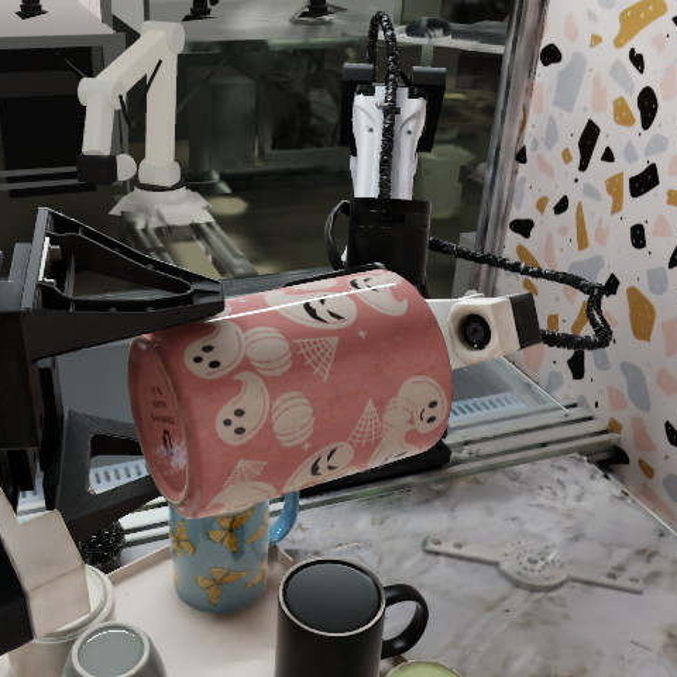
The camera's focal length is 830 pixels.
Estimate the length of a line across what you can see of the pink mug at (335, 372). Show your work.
Physical span ~ 13.9 cm
Endpoints: (136, 432), (444, 340)
Apparent span = sqrt((444 - 136)**2 + (432 - 340)**2) = 321 px
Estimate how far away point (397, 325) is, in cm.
34.5
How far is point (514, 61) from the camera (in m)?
1.059
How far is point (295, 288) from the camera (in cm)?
35.8
